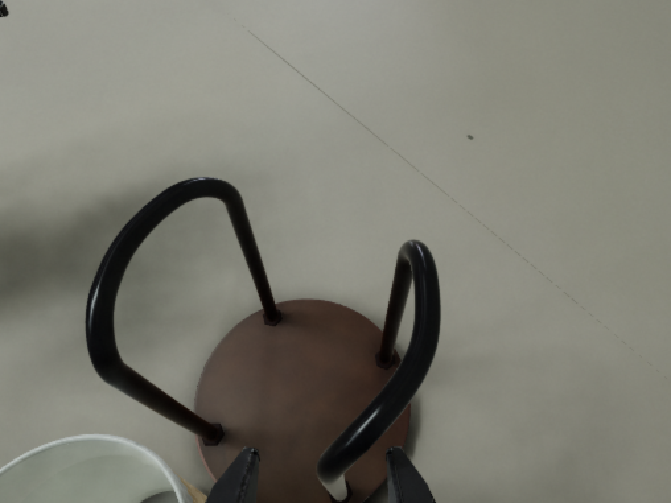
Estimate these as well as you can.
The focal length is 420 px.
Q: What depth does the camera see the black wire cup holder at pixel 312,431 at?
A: 19.7 cm.
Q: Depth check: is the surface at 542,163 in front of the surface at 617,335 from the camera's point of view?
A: No.
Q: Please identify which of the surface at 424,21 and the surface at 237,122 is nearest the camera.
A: The surface at 237,122.
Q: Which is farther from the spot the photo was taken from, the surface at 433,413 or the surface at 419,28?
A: The surface at 419,28.
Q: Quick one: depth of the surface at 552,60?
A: 36.2 cm.
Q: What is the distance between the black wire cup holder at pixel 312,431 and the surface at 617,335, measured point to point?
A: 17.1 cm.
